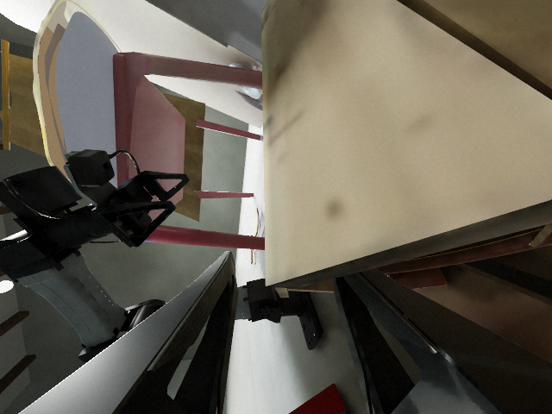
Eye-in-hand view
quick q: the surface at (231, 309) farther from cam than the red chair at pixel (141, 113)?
no
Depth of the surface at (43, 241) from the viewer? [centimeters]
28.0 centimeters
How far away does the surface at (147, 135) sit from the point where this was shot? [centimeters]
55.1 centimeters
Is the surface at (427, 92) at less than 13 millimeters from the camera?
no
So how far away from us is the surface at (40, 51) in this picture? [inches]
11.9 inches
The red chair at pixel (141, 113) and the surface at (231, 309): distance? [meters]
0.631 meters
